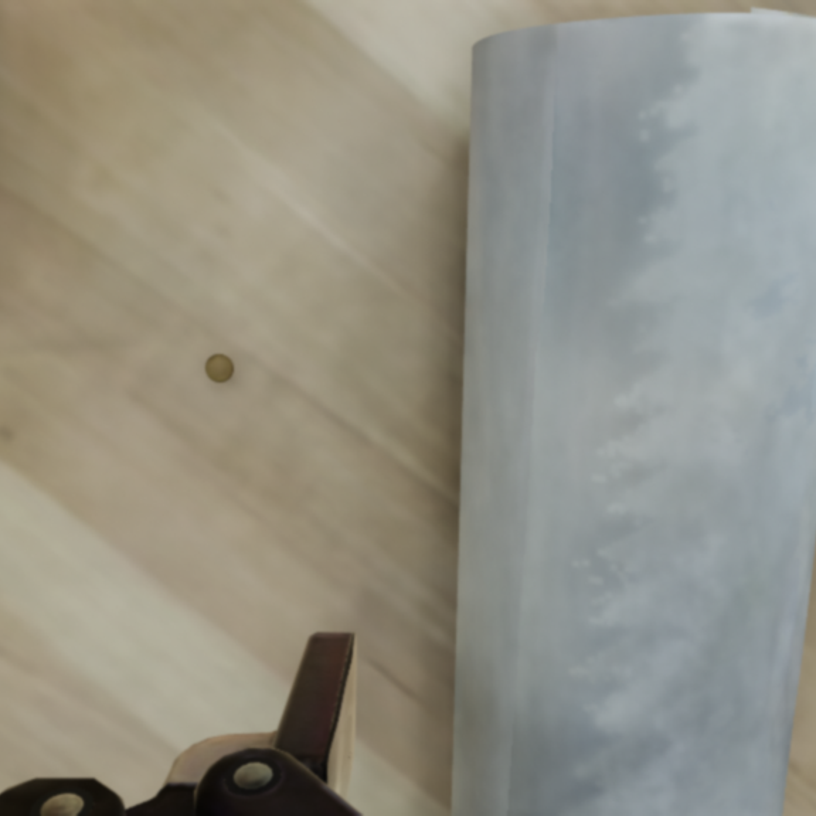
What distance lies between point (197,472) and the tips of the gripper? 87mm
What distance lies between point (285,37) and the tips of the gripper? 125mm
